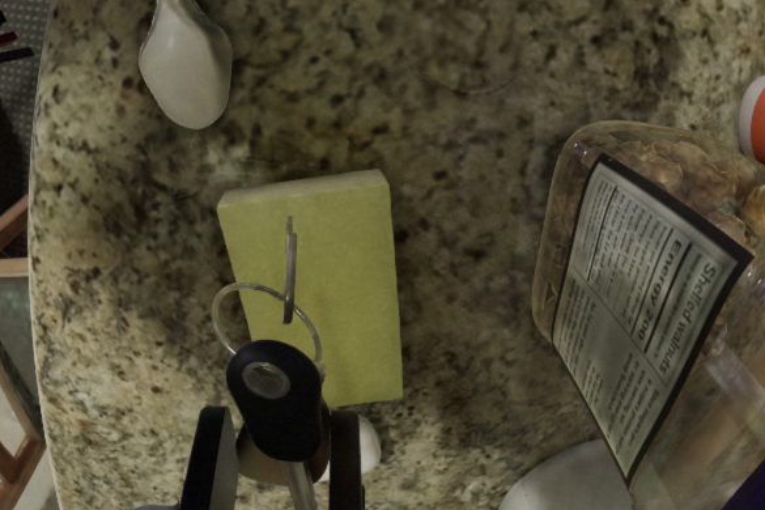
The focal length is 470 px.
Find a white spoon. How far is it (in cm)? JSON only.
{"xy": [188, 89], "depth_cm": 16.0}
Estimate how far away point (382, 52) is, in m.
0.164
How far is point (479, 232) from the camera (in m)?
0.206
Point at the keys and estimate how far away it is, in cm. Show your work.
Location: (293, 442)
Edges: (226, 380), (322, 362)
Span in pixels = sqrt((322 - 226)^2 + (380 - 362)^2) = 98 px
Actual span: about 2.0 cm
Distance from the camera = focal length * actual span / span in pixels = 470 * 2.0 / 98 = 9.6 cm
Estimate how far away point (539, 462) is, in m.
0.302
